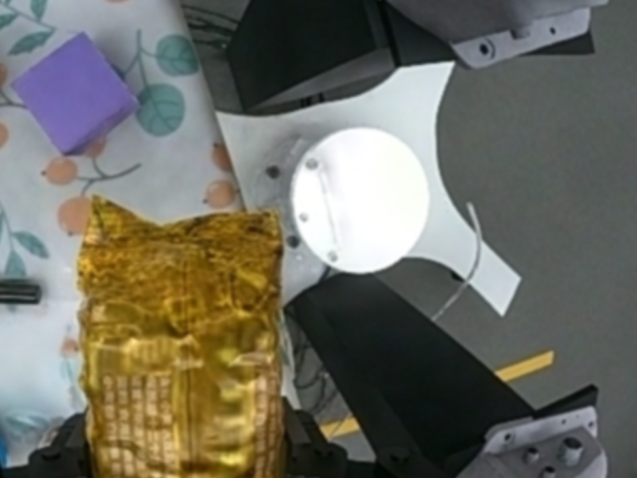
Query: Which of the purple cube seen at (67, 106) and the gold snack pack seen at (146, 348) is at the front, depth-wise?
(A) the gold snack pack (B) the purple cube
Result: A
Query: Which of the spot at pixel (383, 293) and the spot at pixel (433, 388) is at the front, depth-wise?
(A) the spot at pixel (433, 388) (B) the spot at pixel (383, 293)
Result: A
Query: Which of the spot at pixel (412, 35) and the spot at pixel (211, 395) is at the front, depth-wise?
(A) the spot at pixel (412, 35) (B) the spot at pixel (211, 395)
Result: B
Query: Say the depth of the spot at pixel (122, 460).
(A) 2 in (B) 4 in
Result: B
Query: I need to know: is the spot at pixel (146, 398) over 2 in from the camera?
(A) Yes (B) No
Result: A
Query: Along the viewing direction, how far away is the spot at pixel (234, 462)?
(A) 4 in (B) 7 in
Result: A
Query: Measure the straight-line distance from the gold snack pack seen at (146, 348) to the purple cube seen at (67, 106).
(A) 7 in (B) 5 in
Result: A
